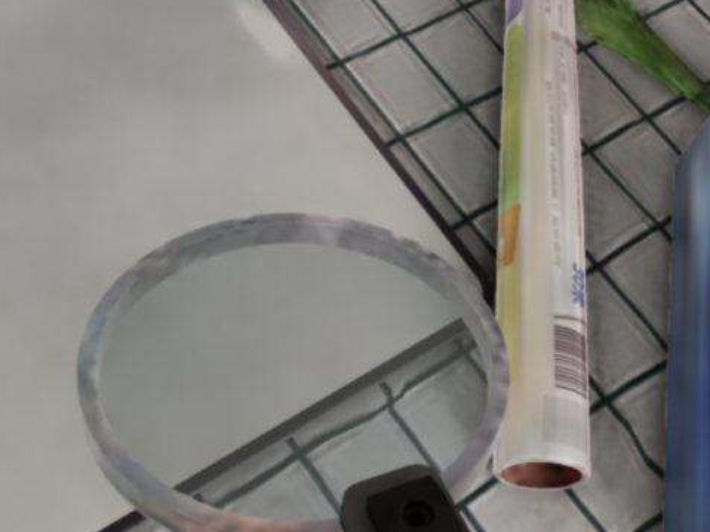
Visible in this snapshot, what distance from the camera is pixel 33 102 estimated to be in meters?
0.438

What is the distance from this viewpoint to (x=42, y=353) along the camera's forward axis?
390 mm

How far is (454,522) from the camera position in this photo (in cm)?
21.4

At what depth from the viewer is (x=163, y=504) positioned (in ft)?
0.748

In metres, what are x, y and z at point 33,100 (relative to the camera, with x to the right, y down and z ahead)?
(-0.129, -0.067, 0.439)

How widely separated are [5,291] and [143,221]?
5.6cm

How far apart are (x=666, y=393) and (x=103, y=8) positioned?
0.943 ft

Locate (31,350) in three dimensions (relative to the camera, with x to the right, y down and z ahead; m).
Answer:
(-0.114, 0.029, 0.390)

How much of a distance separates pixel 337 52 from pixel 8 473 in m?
0.229

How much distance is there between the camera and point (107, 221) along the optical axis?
0.419 metres

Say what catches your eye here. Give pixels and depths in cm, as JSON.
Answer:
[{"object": "long cling film tube", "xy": [549, 417], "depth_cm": 38.1}]

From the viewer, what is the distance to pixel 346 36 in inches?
19.35

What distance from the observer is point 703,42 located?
53.1 centimetres

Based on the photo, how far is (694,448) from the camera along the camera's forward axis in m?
0.388
